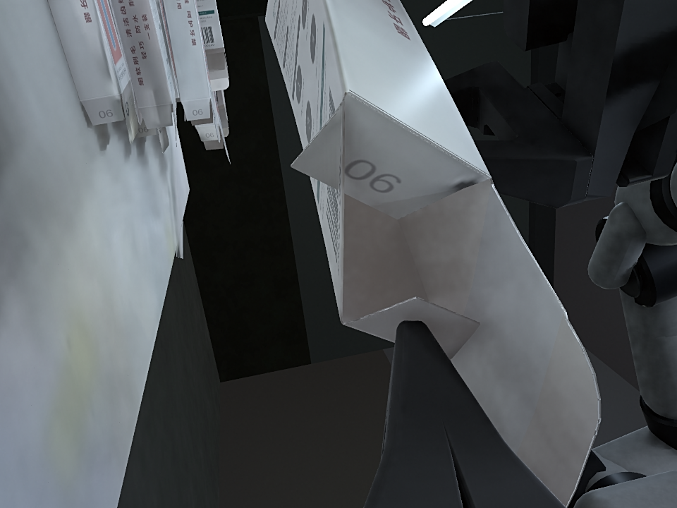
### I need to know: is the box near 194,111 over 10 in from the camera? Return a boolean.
True

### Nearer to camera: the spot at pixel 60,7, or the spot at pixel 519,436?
The spot at pixel 519,436 is closer.

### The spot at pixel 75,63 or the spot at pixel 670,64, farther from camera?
That would be the spot at pixel 75,63.

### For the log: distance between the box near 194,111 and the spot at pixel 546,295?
I'd say 19.2 in.

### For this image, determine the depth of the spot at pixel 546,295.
2.8 in.

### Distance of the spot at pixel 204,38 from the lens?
I'd estimate 22.5 in.

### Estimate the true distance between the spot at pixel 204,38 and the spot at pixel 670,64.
The distance is about 20.3 in.

